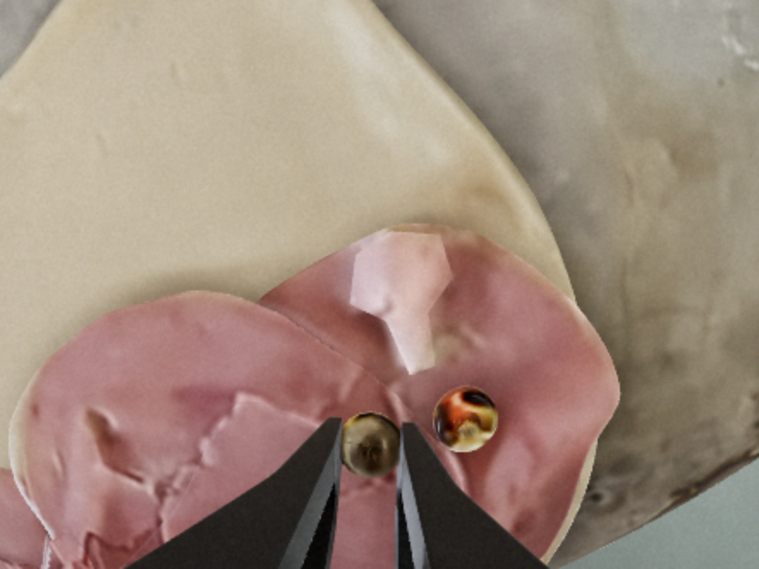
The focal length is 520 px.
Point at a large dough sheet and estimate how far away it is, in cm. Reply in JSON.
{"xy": [133, 157], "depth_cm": 12.7}
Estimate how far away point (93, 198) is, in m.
0.130
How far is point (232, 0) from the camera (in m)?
0.116
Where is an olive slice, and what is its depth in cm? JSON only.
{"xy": [366, 430], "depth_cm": 11.3}
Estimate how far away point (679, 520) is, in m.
1.263
